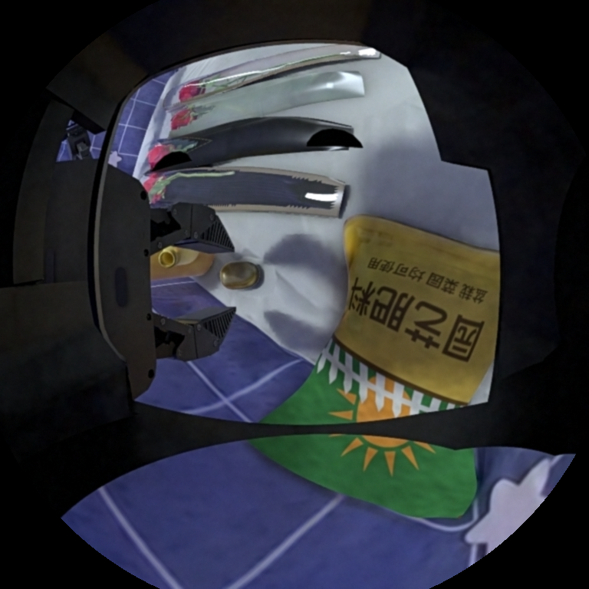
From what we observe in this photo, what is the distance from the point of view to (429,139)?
13.3 centimetres

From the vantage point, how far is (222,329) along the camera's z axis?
0.173 metres

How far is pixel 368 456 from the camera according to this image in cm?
11.9

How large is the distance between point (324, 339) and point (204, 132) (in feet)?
1.126

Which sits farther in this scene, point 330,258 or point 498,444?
point 330,258

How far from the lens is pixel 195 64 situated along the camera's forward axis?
0.343m

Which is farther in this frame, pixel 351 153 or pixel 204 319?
pixel 351 153

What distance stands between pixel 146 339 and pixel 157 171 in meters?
0.408

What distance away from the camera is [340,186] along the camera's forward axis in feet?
0.580

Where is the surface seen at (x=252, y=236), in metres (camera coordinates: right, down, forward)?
(-0.048, -0.067, 0.250)

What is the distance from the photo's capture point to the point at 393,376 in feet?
0.427

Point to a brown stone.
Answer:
(246, 279)

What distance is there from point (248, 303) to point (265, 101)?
0.263 metres

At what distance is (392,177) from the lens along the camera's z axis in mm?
158

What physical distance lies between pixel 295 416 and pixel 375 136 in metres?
0.252

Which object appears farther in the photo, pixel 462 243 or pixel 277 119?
pixel 277 119

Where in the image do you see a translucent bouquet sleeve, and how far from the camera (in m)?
(262,102), 0.211 m

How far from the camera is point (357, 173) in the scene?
174 millimetres

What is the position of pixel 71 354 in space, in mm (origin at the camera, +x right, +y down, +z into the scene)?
(-23, 6, 14)
